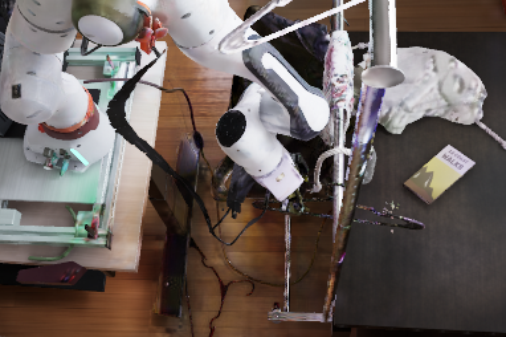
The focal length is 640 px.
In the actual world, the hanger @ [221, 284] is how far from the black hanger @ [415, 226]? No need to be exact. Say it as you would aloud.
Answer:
eighty-six centimetres
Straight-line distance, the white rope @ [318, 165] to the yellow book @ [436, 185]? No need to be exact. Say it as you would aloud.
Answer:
forty-nine centimetres
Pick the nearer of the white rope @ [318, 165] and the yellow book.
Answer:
the white rope
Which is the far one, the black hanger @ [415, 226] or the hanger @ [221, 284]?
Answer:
the hanger
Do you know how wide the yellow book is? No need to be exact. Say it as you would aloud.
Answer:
nine centimetres
